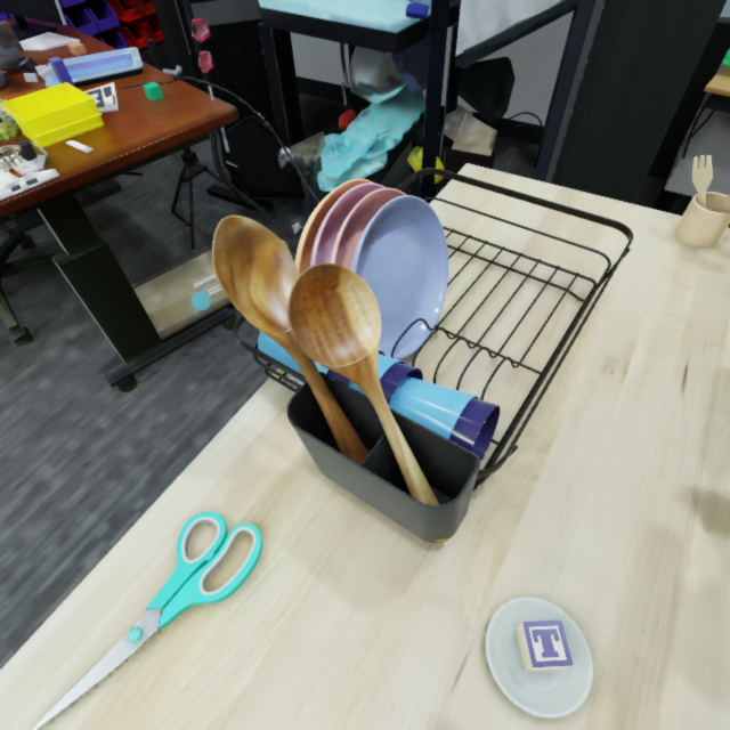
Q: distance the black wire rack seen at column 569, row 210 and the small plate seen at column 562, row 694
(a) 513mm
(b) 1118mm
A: a
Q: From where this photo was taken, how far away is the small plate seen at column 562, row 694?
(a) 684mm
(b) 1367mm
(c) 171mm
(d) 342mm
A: d
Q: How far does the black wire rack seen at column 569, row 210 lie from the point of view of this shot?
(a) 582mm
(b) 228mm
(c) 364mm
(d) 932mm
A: a
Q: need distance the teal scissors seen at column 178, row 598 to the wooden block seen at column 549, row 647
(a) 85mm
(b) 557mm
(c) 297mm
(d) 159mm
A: c
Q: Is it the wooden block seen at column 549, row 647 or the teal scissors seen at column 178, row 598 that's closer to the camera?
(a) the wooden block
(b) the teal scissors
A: a
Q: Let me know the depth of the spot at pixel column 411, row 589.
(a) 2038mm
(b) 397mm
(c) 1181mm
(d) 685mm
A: b
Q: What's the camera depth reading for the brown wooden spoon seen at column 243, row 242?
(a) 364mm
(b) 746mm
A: a
